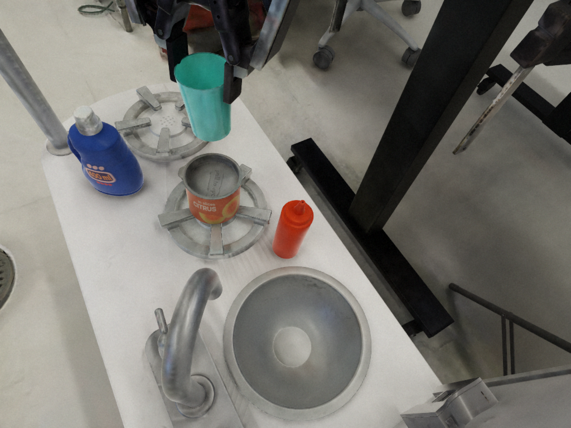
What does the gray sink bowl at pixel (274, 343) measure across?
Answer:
roughly 164 mm
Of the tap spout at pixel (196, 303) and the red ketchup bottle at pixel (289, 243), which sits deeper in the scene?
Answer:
the red ketchup bottle
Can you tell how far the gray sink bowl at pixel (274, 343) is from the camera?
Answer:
roughly 448 mm
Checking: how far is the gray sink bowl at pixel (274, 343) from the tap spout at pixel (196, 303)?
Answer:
roughly 235 mm
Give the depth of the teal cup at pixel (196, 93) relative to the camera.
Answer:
roughly 291 mm
